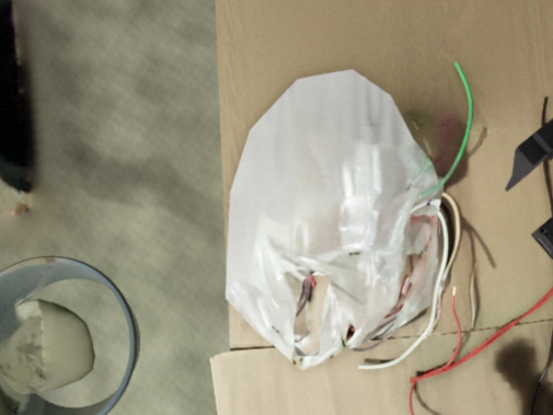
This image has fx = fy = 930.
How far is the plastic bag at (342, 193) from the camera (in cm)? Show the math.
True size ≈ 30.9 cm
Edges: (302, 369), (369, 80)
Apparent size = √((369 - 302)² + (369 - 80)²) = 297 px
Depth = focal length · true size / apparent size = 930 · 30.9 / 297 = 96.8 cm
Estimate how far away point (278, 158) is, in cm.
97.5
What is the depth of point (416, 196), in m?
0.959
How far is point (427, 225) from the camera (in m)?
0.976
